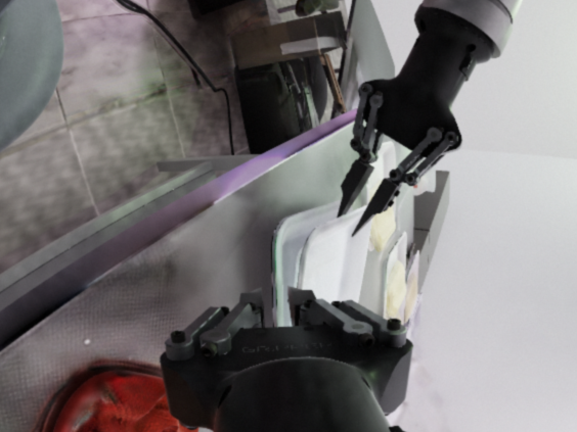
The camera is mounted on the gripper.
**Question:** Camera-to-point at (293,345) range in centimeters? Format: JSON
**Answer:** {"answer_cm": 12.1}

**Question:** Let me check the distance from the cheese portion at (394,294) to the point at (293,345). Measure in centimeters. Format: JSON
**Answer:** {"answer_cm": 53.9}

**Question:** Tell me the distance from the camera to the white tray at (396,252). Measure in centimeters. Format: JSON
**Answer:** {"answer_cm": 65.8}

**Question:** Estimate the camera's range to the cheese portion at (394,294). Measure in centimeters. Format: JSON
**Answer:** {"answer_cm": 61.3}

